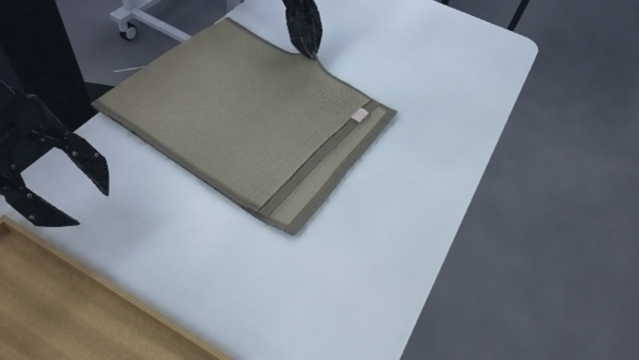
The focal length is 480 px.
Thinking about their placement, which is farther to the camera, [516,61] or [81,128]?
[516,61]

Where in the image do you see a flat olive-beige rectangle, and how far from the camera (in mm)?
(244, 112), 823 mm

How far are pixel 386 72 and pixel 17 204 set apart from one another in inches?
26.21

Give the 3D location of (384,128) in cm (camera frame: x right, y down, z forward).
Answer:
(11.5, -9.1, 84.9)

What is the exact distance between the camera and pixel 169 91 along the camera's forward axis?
835mm

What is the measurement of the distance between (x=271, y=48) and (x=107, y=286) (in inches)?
21.33

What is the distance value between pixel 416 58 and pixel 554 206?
114.9cm

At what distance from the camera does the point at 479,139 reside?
0.858 metres

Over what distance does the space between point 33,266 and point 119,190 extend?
151 mm

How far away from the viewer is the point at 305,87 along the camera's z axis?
0.875 metres

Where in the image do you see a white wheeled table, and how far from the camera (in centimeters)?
[127, 30], 205.4 centimeters

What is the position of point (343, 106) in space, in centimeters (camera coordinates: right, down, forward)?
(4.3, -13.0, 85.4)

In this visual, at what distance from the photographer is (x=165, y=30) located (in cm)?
199.1

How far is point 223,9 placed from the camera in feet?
7.650

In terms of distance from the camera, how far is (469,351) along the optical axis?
4.734ft

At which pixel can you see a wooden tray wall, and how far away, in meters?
[110, 285], 0.596 meters

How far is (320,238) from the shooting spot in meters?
0.698

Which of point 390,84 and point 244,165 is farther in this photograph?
point 390,84

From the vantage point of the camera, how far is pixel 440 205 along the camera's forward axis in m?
0.759

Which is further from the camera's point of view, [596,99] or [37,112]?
[596,99]
